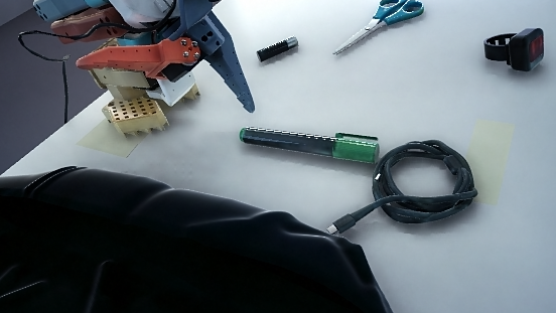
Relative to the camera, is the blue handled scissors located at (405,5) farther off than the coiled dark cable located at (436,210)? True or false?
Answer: true
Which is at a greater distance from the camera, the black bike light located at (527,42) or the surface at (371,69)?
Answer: the surface at (371,69)
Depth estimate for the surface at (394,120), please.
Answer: 13.8 inches
